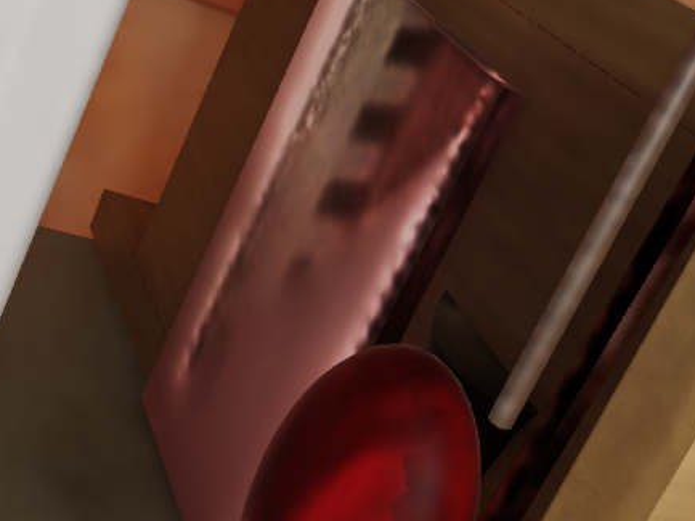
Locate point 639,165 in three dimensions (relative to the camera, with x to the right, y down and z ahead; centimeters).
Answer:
(10.0, -3.3, 42.7)

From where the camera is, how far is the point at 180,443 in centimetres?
91.2

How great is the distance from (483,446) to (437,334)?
0.201 ft

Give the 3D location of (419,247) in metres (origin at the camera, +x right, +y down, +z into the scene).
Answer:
(0.040, -0.007, 0.691)

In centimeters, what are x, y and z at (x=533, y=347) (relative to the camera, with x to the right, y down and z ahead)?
(6.7, 3.1, 45.3)

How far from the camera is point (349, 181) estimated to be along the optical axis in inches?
30.85

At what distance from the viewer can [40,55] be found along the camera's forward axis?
274 mm

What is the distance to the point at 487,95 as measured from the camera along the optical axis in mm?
668

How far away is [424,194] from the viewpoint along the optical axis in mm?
700

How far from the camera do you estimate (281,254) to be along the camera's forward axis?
84.3 cm

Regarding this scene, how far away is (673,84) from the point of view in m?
0.419

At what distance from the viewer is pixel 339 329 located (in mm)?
749

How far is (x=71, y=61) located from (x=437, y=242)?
42.9cm

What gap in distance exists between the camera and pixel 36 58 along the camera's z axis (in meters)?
0.274

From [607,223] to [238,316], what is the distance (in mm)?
476

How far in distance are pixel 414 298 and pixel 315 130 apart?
18.6cm
